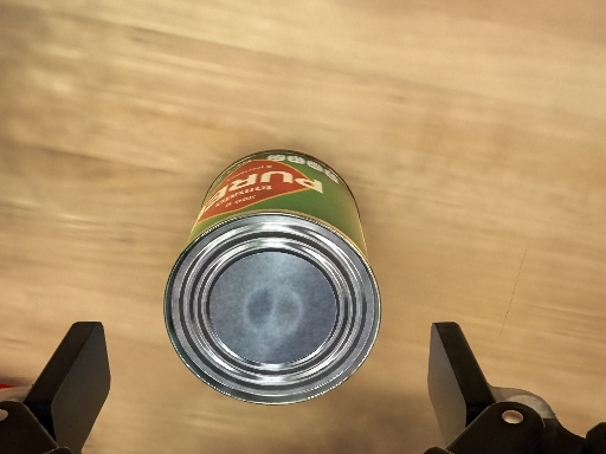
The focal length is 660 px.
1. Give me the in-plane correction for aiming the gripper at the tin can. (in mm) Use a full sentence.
Relative to where the gripper currently aims, the tin can lies 7 millimetres to the right and 6 millimetres up.
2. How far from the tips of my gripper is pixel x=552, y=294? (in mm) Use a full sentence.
The gap from the gripper tips to pixel x=552, y=294 is around 153 millimetres.
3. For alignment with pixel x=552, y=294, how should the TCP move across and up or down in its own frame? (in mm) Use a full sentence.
The in-plane displacement from the gripper axis to pixel x=552, y=294 amounts to 117 millimetres to the right and 37 millimetres down.
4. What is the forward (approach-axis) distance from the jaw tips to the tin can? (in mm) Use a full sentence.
The remaining forward travel before the fingers are even with the tin can is 18 millimetres.
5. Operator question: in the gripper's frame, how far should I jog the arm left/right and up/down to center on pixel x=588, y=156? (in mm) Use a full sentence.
To line the gripper up with pixel x=588, y=156 in its own frame, it should move 123 millimetres to the right and 25 millimetres up.
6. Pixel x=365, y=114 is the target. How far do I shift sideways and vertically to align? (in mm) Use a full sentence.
To line the gripper up with pixel x=365, y=114, it should move 34 millimetres to the right and 42 millimetres up.
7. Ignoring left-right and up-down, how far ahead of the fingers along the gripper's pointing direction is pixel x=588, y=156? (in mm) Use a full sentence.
The approach-axis offset between the TCP and pixel x=588, y=156 is 92 millimetres.
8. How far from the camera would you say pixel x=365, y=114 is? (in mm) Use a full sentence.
The camera is separated from pixel x=365, y=114 by 257 millimetres.
